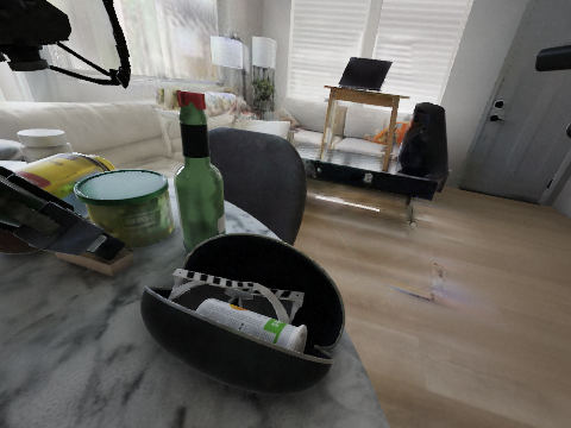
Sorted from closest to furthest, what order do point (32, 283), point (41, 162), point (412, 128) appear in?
point (32, 283), point (41, 162), point (412, 128)

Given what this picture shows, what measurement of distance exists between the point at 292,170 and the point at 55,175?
52.1 centimetres

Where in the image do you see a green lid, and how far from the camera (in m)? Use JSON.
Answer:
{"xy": [117, 187], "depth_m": 0.305}

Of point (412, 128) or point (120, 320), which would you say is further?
point (412, 128)

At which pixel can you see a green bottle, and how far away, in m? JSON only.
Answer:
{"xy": [205, 216], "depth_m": 0.275}

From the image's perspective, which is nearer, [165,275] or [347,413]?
[347,413]

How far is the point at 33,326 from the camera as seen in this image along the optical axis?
221 millimetres

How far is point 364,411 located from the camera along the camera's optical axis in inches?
6.39

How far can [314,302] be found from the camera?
8.80 inches

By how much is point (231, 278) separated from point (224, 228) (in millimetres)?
68

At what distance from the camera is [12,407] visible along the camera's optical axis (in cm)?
17.1

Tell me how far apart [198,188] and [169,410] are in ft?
0.586

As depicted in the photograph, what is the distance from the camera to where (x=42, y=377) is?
186 millimetres

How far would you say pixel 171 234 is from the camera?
344 millimetres

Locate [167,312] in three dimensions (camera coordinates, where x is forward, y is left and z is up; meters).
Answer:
(0.168, 0.074, -0.063)

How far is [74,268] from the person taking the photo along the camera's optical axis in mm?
282

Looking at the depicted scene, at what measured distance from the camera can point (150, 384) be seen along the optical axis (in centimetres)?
18.1

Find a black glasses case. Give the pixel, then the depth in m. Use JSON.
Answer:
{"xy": [325, 314], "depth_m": 0.215}

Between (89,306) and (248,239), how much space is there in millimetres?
148

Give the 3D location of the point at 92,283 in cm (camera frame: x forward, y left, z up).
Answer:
(26.3, 18.5, -6.8)
